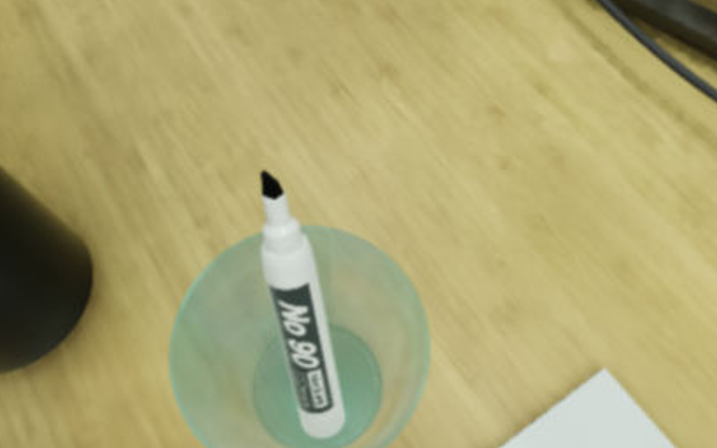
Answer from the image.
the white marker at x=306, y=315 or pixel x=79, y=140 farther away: Pixel x=79, y=140
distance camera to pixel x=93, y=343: 23.2 centimeters
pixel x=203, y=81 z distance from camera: 30.2 centimeters
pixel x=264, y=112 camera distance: 29.2 centimeters
